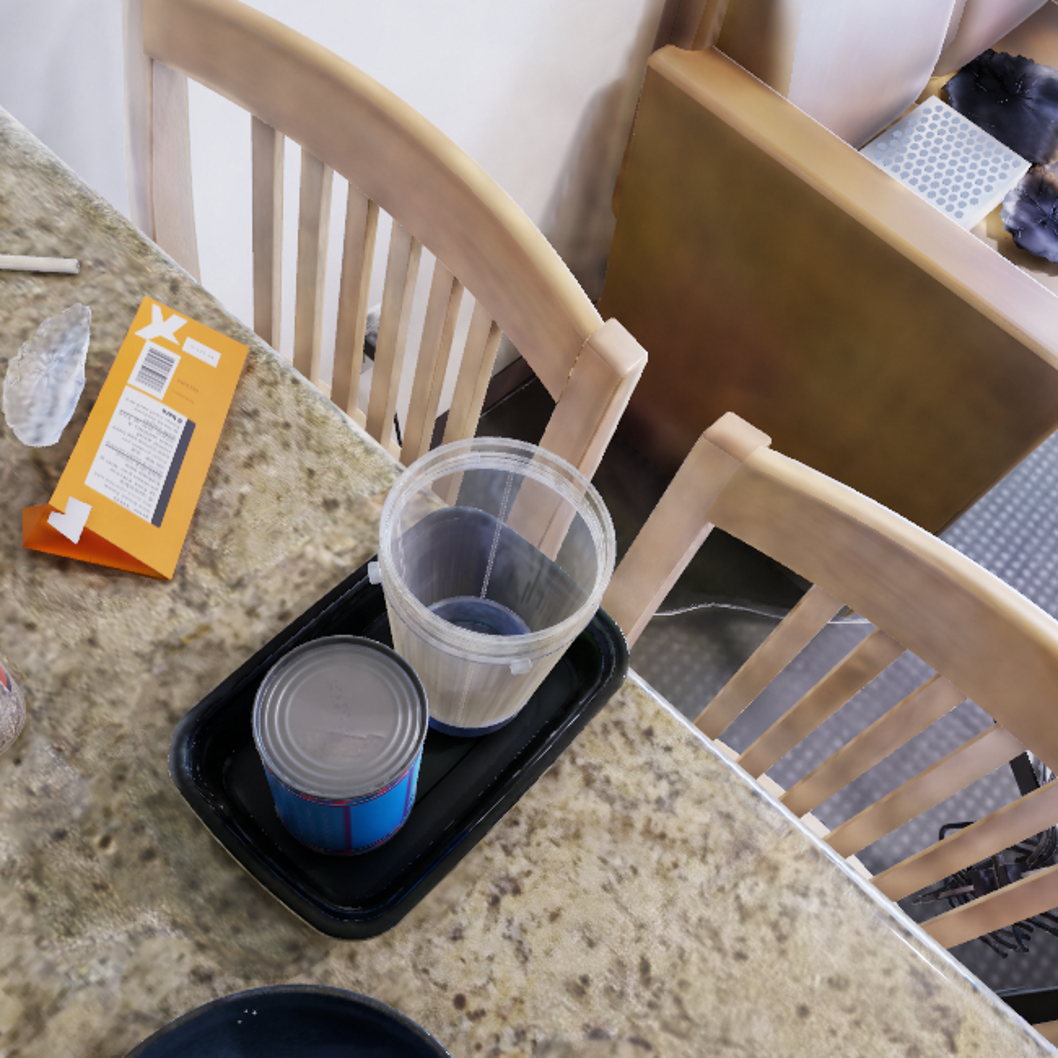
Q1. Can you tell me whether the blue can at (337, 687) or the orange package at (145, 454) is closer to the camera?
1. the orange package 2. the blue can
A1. 2

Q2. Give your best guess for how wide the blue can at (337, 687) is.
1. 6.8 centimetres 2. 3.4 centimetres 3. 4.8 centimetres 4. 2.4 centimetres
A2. 1

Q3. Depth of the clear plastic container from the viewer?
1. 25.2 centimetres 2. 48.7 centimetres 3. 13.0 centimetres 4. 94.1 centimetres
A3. 2

